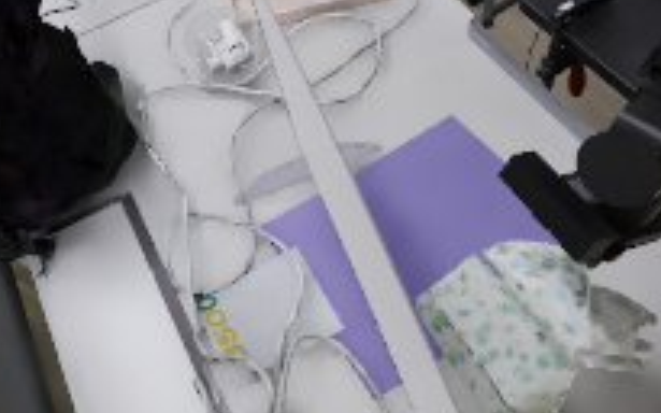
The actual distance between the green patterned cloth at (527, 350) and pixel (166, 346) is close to 0.420 meters.
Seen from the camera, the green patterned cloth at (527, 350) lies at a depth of 0.768 meters.
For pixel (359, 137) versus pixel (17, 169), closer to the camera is pixel (17, 169).
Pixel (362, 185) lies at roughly 1.058 meters from the camera.
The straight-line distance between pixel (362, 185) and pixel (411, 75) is 0.205 meters.
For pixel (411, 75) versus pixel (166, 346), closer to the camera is pixel (166, 346).
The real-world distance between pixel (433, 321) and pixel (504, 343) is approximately 0.085 meters.
